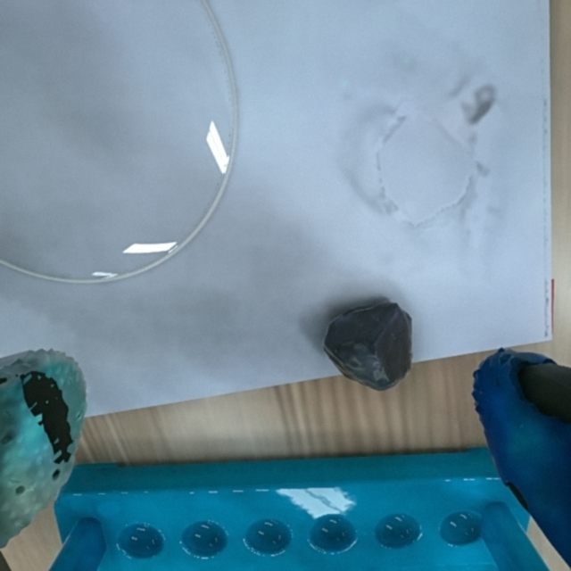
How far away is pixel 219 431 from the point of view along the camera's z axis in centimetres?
13.9

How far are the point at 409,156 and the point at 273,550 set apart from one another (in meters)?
0.138

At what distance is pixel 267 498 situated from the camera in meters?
0.132

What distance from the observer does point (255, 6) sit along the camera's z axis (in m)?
0.099

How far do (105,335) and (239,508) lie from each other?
72 mm

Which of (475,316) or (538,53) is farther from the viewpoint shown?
(475,316)

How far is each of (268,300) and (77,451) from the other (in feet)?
0.296

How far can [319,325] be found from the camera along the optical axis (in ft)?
0.409

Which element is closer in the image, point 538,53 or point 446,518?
point 538,53

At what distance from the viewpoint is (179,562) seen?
0.140m

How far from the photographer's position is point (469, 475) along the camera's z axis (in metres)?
0.130

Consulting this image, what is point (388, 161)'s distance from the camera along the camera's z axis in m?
0.110

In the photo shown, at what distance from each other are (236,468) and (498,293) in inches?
4.06

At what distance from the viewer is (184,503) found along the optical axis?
0.132m

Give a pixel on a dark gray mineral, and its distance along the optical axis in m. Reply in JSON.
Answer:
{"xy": [359, 337], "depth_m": 0.109}

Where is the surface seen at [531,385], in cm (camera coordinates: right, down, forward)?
(3.9, 1.6, 6.2)

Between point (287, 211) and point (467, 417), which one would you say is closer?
point (287, 211)

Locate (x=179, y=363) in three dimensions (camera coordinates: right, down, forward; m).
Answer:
(-0.034, 0.025, 0.128)
